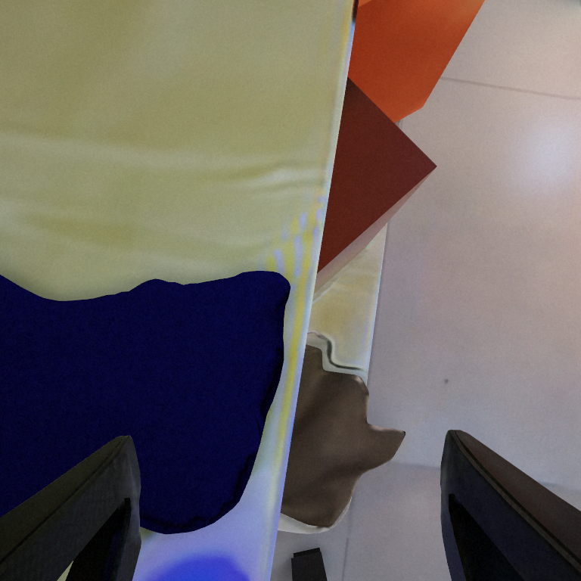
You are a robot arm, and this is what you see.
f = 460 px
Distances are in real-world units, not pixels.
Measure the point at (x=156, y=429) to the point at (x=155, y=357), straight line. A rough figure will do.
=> 0.03 m.
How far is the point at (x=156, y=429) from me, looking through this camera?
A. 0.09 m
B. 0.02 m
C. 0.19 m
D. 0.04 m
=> C
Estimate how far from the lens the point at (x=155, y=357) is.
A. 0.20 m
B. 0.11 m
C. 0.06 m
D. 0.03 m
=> A
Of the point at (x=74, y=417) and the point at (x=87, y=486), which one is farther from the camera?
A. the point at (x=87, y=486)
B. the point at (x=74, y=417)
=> B
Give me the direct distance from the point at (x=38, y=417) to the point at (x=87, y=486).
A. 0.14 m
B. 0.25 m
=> A
